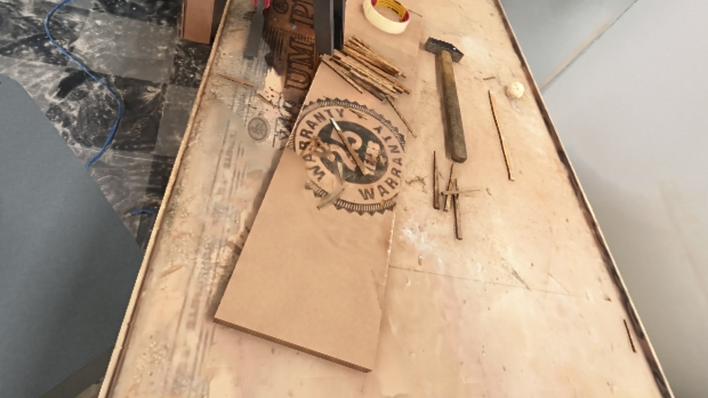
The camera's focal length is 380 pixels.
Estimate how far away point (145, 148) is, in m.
1.097
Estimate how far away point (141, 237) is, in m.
0.954
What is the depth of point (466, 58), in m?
0.795
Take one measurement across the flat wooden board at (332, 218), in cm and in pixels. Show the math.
Real size ≈ 15.7 cm
Edges: (267, 191), (391, 243)
Apparent size = √((391 − 267)² + (243 − 191)²) = 134 px
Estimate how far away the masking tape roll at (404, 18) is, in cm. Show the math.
Real size ≈ 9.0 cm
Edges: (365, 1), (406, 25)
Apparent size = √((406 − 365)² + (25 − 1)²) = 48 px
Depth = focal length × real size ÷ apparent size = 380 × 9.0 ÷ 48 = 71.2 cm
